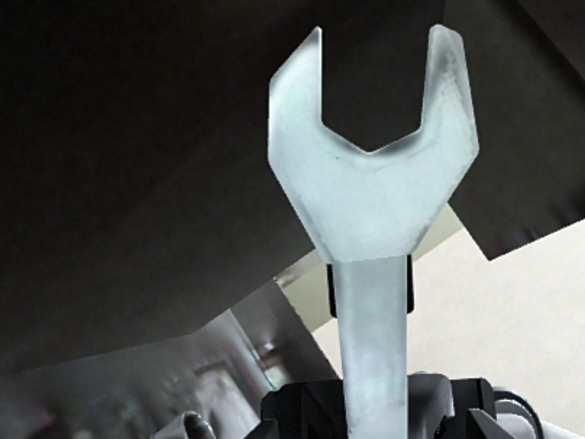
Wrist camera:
- distance between the small metal ring located at x=193, y=438 and the silver open ended spanner located at x=390, y=212: 221 millimetres.
- the surface at x=6, y=87 to the surface at x=216, y=15 straight line: 36 millimetres.
- depth reading for the small metal ring located at x=193, y=438: 277 millimetres.
- viewer distance to the silver open ended spanner located at x=390, y=212: 103 millimetres.
- the surface at x=514, y=138 depth estimate: 153 millimetres.
- the surface at x=76, y=338 distance from lens: 224 millimetres.
- the surface at x=168, y=206 observed depth: 159 millimetres.
